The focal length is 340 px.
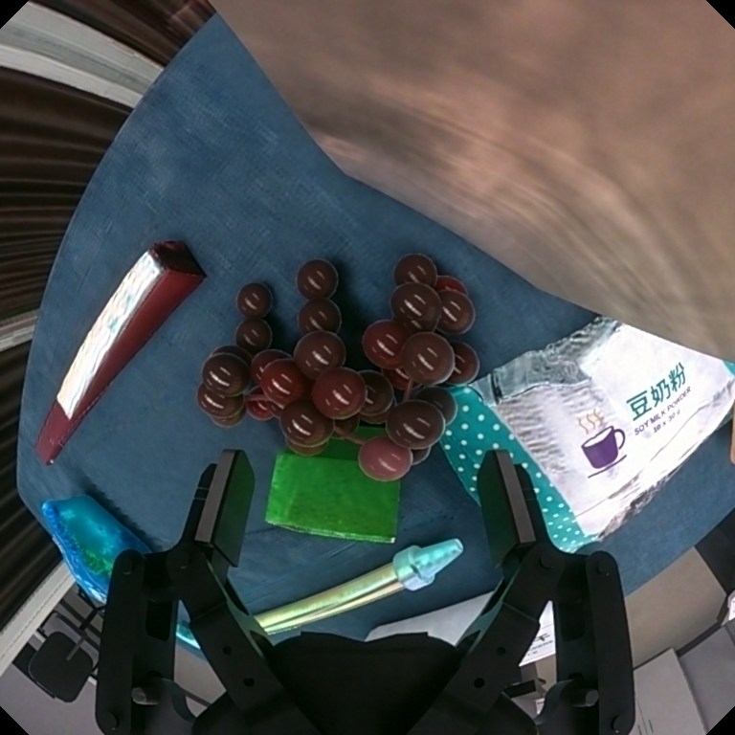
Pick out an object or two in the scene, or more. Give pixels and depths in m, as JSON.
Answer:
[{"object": "dark red grapes", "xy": [322, 377], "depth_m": 0.123}]

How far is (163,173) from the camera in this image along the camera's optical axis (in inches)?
6.25

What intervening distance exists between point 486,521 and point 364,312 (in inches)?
4.46

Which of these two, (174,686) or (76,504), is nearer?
(174,686)

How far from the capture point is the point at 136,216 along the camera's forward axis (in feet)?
0.554

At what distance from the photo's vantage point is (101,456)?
0.785ft

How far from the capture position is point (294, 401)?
0.415ft

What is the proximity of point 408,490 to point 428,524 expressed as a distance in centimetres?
3.4

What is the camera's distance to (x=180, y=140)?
0.496 feet

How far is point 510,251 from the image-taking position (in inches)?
5.05

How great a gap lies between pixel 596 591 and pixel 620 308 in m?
0.079

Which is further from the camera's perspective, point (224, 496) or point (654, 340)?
point (654, 340)

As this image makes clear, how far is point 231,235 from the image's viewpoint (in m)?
0.168

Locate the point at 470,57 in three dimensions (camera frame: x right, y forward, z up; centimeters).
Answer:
(1.1, 2.4, 3.2)

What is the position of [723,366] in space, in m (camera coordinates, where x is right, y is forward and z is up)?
(0.203, 0.121, 0.001)

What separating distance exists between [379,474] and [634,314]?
0.344ft

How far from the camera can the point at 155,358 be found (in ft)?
0.648
